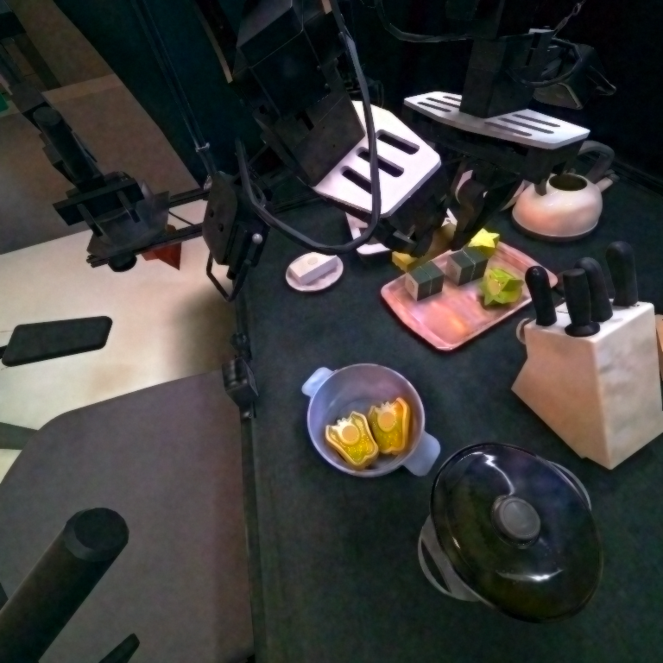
Are the camera and point (268, 451) less than 30 cm apart? Write 1 for yes and 0 for no.
0
Tell me: point (659, 498) or the black utensil at (582, 315), which is nearer the camera?
The black utensil at (582, 315).
Determine the distance from the black utensil at (582, 315) to the dark green sushi slice at (460, 264). (in centimetres)
About 22.4 cm.
In this picture, how far from the camera is point (336, 516)? (in centimetres)
About 32.3 cm.
the depth at the toy knife at (621, 264)? (in centimetres)
About 25.9 cm.
Need the farther of the dark green sushi slice at (460, 264) and the dark pot lid at (508, 551) from the camera.
The dark green sushi slice.
Please tell me the depth of point (417, 500) as seen from the camera. (in centimetres)
About 32.1 cm.
